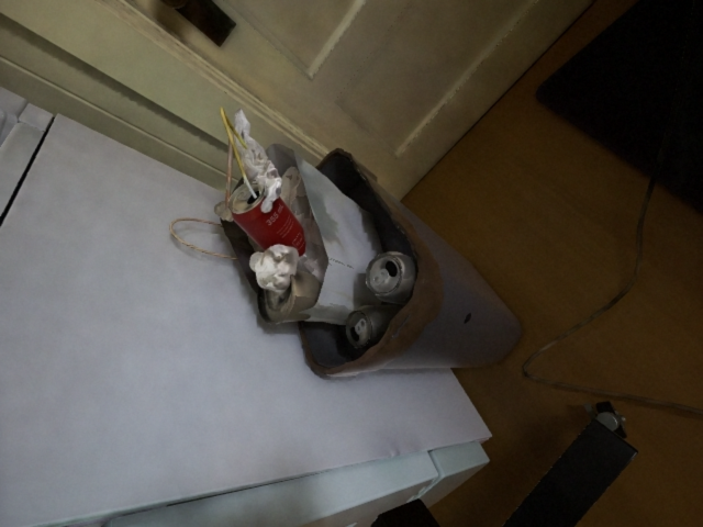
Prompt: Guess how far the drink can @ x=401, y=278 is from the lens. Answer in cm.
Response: about 39.5 cm

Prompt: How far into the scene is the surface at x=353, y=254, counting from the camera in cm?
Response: about 47.8 cm

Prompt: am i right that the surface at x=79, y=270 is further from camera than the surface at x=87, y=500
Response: yes

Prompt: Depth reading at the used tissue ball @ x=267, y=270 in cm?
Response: about 40.0 cm

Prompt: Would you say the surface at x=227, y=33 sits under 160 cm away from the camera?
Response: yes

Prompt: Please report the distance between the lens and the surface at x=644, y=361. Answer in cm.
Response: about 64.8 cm

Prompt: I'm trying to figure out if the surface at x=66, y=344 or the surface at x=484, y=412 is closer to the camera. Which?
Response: the surface at x=66, y=344

